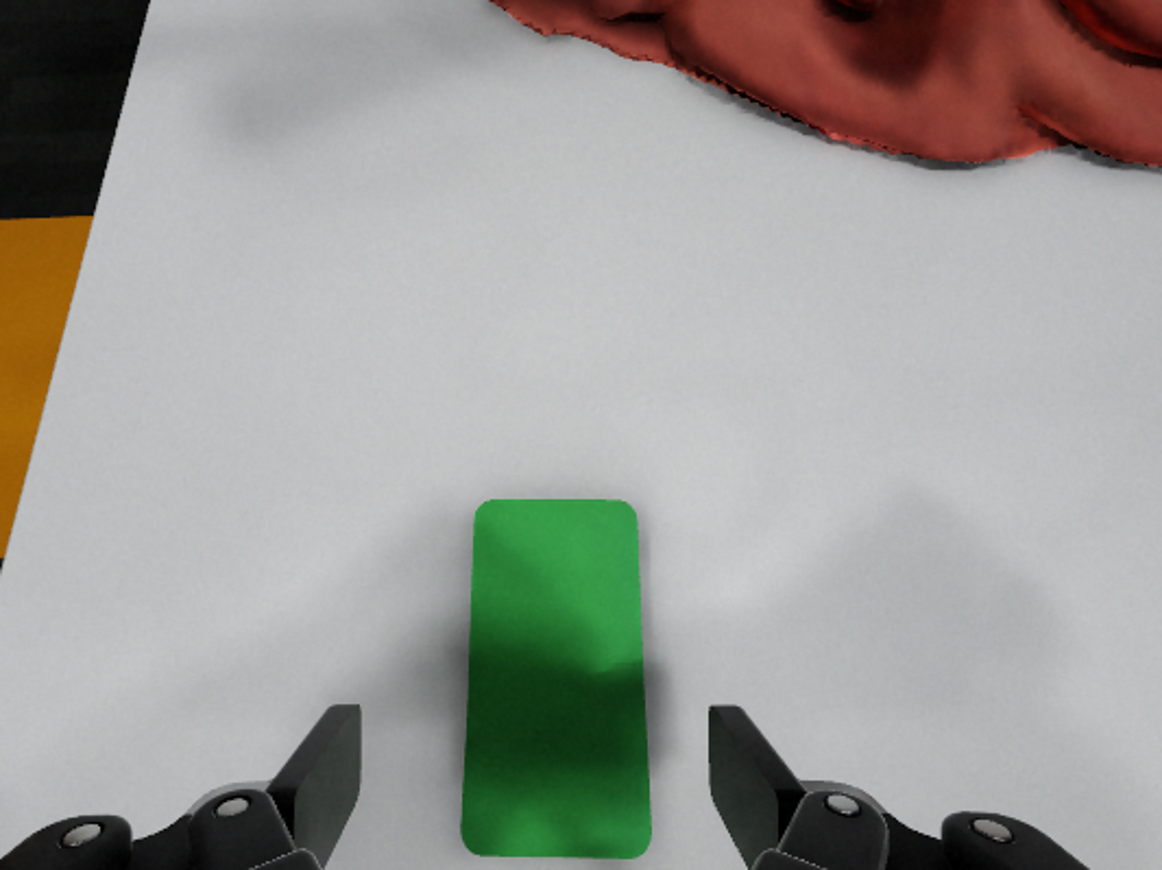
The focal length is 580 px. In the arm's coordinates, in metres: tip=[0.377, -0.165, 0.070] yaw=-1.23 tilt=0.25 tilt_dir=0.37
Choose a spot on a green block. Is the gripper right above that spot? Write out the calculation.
Green block: at (565, 735)
Where the gripper would land: (536, 705)
Error right in the picture ≈ 0.009 m
Error up in the picture ≈ -0.008 m
Picture right, in the arm's axes = (cos(yaw), sin(yaw)) = (cos(-1.23), sin(-1.23)) = (0.334, -0.942)
Picture up, in the arm's axes = (-sin(yaw), cos(yaw)) = (0.942, 0.334)
Move = error right × picture right + error up × picture up = 0.009 × (0.334, -0.942) + (-0.008) × (0.942, 0.334) = (-0.005, -0.011) m
New position = tip + move = (0.377, -0.165) + (-0.005, -0.011) = (0.372, -0.176) m
Length of the move = √((-0.005)² + (-0.011)²) = 0.012 m
Lined up (within 0.02 m)? 0.012 < 0.02, so yes
